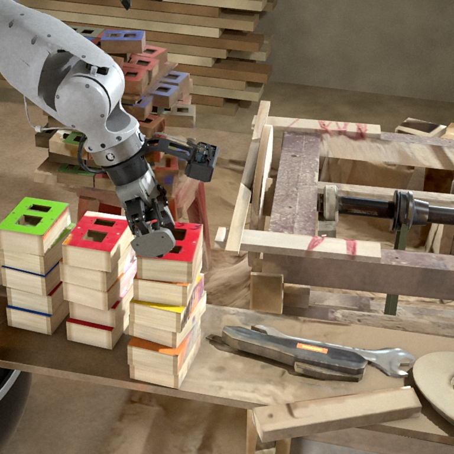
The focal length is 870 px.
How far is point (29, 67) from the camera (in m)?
1.165
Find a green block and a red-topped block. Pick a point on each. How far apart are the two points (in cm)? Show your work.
Green block: at (21, 226), depth ≈ 139.7 cm
Red-topped block: at (114, 235), depth ≈ 138.3 cm
Gap in the image plane ≈ 15.3 cm
Depth gap = 139.7 - 138.3 = 1.4 cm
Total distance = √(gap in the image plane² + depth gap²) = √(15.3² + 1.4²) = 15.4 cm
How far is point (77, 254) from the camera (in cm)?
135.7
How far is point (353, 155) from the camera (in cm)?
207.6
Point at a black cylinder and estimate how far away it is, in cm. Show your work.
Location: (411, 207)
Edges: (396, 190), (396, 230)
Apparent size = 230 - 190 = 40 px
Physical size ≈ 8.5 cm
Distance = focal length × physical size / apparent size = 870 × 8.5 / 40 = 184.9 cm
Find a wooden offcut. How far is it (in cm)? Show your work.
Location: (407, 401)
Edges: (254, 425), (421, 404)
Apparent size = √((421 - 254)² + (425 - 404)²) = 168 px
Physical size ≈ 25.8 cm
Distance = focal length × physical size / apparent size = 870 × 25.8 / 168 = 133.6 cm
